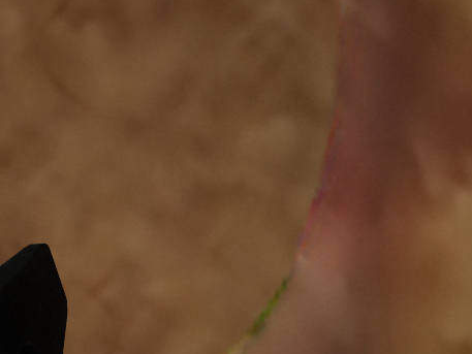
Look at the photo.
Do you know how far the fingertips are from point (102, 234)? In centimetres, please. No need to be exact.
Looks like 15 centimetres.

